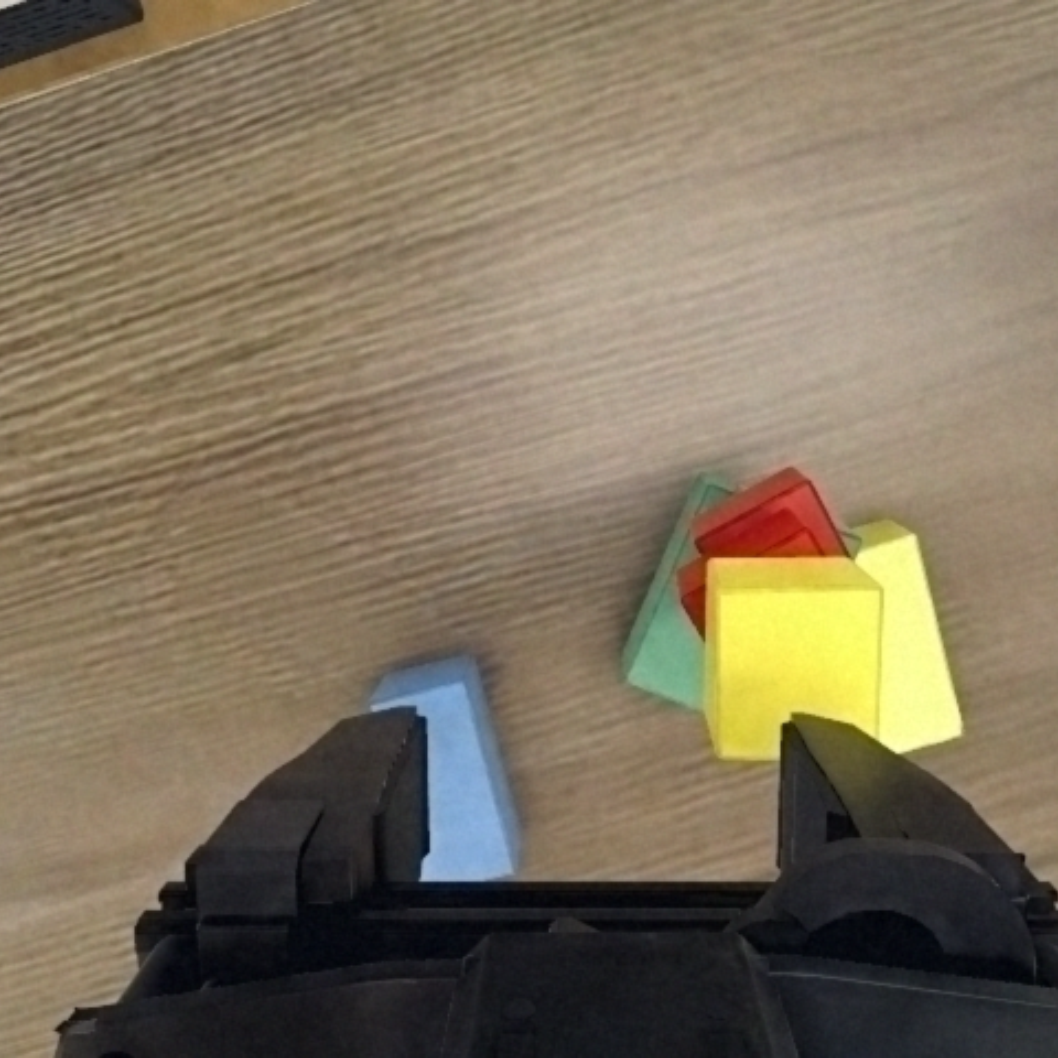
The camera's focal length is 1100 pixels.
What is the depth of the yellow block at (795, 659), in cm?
20.0
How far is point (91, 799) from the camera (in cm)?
34.8
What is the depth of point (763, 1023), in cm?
8.8
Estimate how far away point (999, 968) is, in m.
0.107
